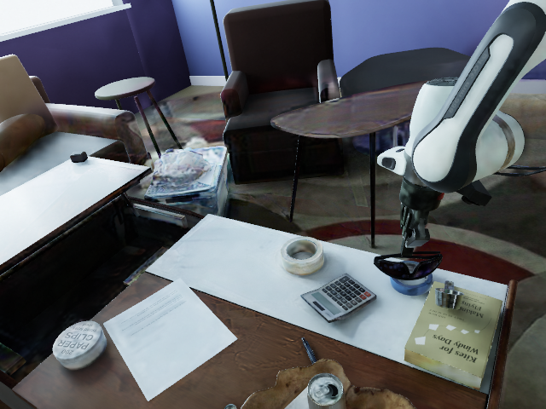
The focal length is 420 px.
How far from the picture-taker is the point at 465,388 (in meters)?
0.751

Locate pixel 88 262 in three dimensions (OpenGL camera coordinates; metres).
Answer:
(-0.651, -0.203, -1.468)

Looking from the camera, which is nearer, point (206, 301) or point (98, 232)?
point (206, 301)

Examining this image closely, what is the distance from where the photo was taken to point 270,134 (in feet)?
7.038

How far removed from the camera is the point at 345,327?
2.954ft

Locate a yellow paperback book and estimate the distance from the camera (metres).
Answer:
(441, 347), 0.786 metres

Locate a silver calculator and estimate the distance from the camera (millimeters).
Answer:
(349, 296), 953 millimeters

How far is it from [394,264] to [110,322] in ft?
2.244

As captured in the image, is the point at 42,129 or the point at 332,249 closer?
the point at 332,249

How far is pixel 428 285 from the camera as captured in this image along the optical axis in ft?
3.106

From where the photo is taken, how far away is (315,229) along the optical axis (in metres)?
1.884

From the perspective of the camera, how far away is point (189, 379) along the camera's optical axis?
847 mm

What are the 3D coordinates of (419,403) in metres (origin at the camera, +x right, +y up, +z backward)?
(0.260, -0.353, -0.739)

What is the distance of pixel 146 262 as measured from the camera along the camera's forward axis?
1.234 meters

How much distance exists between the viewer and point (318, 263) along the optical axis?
3.462ft

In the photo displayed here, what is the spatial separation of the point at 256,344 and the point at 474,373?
424 mm

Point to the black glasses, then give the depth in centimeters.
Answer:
(393,272), 83.9 centimeters

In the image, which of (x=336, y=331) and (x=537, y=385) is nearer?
(x=336, y=331)

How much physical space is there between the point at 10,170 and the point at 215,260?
3.827ft

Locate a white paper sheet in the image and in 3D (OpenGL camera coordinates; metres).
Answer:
(173, 315), at (-0.239, -0.268, -1.003)

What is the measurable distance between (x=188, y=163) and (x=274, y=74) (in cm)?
94.3
